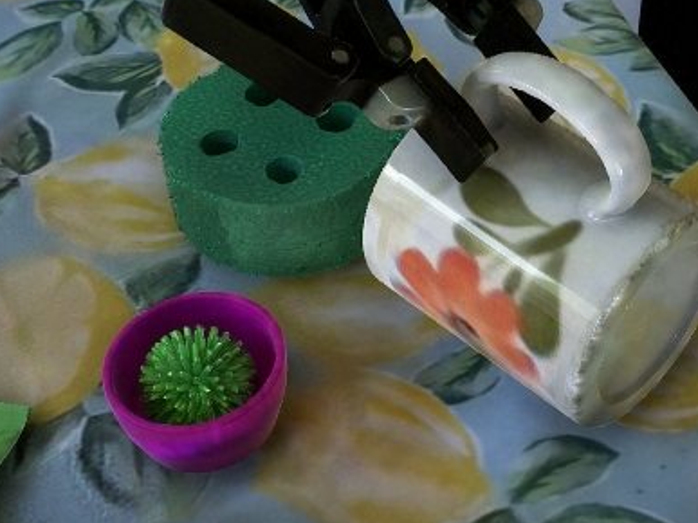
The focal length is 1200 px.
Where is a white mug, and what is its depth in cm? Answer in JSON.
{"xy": [583, 233], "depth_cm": 37.4}
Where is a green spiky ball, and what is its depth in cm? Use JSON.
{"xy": [204, 385], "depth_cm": 39.2}
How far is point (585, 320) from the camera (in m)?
0.365
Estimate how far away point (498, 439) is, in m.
0.413
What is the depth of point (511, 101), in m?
0.425
